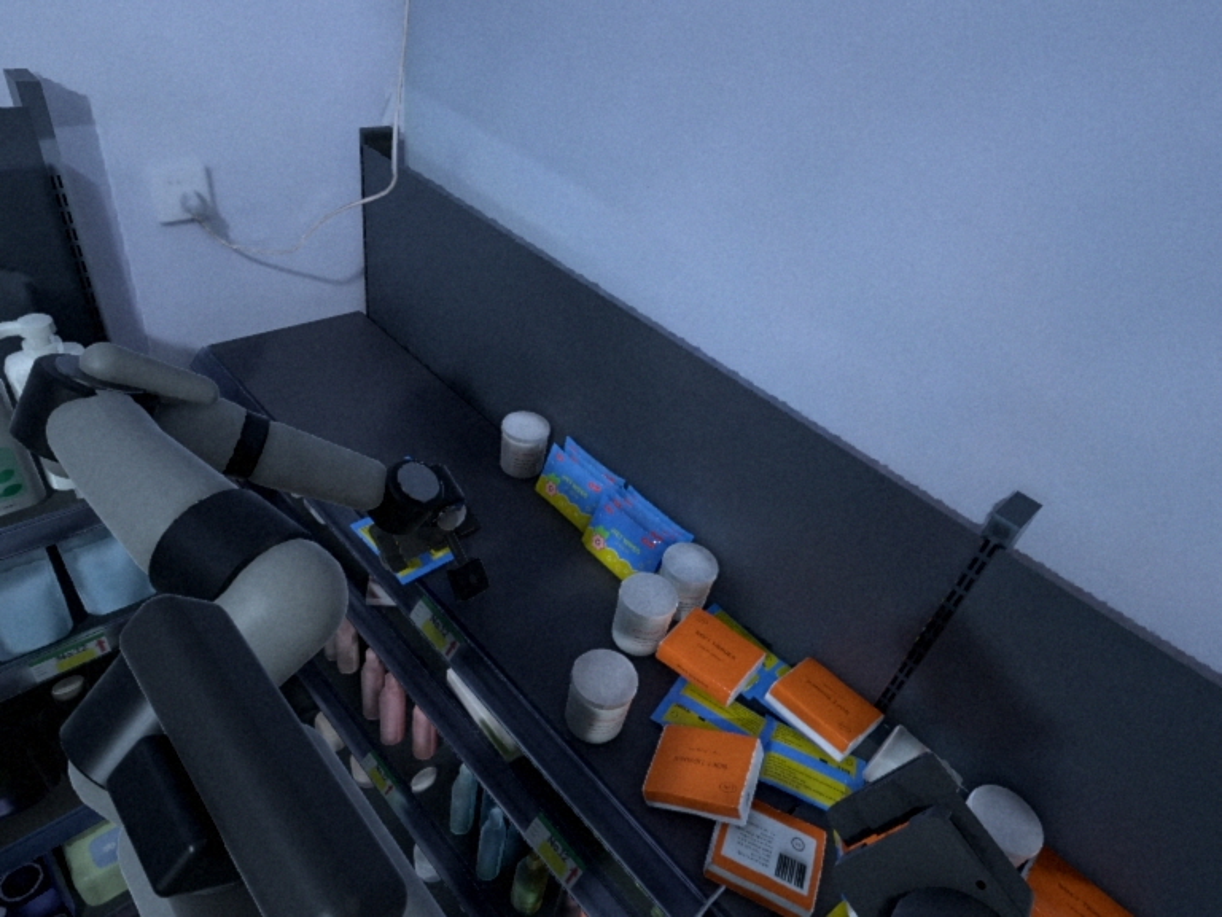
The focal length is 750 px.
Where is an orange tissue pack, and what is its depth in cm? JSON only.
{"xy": [672, 777], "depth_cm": 79.6}
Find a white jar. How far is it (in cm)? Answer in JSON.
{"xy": [594, 725], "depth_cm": 83.4}
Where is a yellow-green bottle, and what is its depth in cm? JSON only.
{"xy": [524, 898], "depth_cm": 119.3}
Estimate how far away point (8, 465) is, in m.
0.89
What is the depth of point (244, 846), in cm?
26.9
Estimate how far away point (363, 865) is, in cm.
27.0
